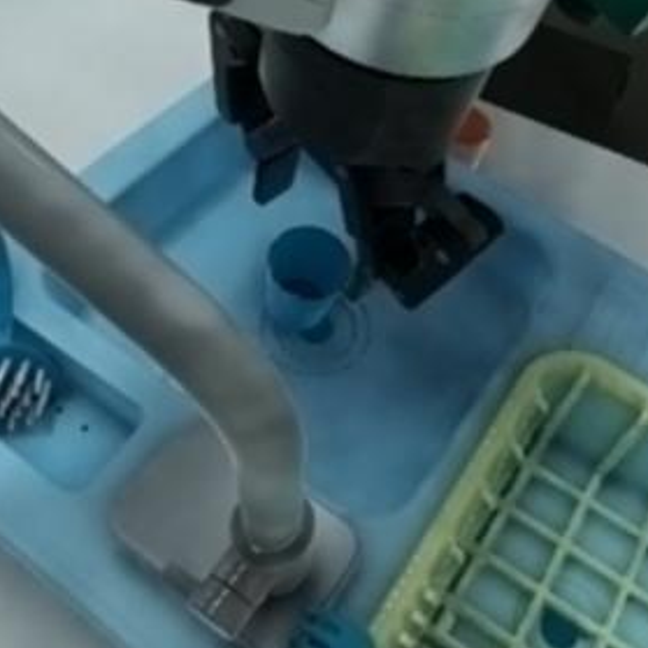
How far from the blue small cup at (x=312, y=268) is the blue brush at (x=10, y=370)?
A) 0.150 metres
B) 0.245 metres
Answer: A
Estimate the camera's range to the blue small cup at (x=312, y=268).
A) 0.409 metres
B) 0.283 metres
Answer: A
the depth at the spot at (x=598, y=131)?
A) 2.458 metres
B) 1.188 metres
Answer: B
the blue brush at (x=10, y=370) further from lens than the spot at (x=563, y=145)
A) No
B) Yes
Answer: A
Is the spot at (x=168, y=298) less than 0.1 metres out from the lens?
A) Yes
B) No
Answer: B
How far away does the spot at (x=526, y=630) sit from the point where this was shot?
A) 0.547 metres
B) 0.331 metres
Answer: B
